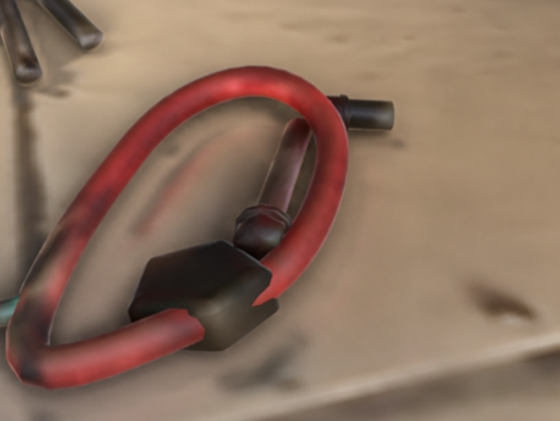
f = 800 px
> Is the dark brown bolt located at [57, 2] more remote from the camera than the black angular block located at [206, 285]?
(A) No (B) Yes
(B)
> Is pixel [327, 247] more remote from the camera than pixel [101, 131]?
(A) Yes (B) No
(B)
> Is pixel [303, 240] more remote from the camera than pixel [407, 54]?
(A) Yes (B) No
(B)
> Is pixel [310, 135] more remote from the camera than pixel [298, 301]?
(A) No (B) Yes
(B)
> Quick one: depth of pixel [482, 315]?
(A) 241 millimetres (B) 149 millimetres
(B)
